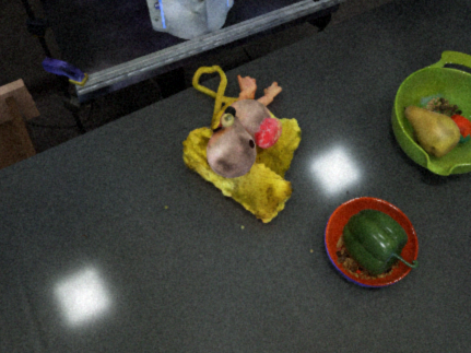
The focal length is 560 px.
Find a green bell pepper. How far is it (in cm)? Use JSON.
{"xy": [384, 236], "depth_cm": 77.6}
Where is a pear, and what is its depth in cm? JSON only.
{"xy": [442, 141], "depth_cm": 89.6}
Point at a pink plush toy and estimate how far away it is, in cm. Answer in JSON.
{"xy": [234, 125], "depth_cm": 82.7}
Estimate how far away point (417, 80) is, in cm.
95.4
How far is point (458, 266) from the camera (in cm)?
85.6
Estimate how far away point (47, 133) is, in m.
2.007
